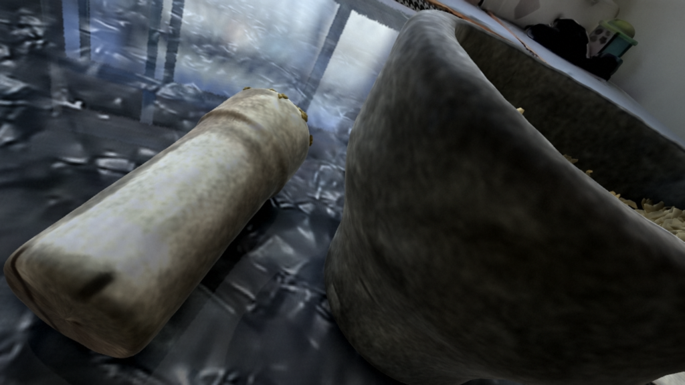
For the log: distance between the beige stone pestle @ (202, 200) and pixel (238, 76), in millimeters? Straight line: 138 millimetres.
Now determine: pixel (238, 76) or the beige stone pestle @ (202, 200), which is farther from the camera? The more distant is pixel (238, 76).
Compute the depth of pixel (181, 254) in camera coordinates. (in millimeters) Depth: 83 millimetres.
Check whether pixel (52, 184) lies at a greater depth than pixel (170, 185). yes
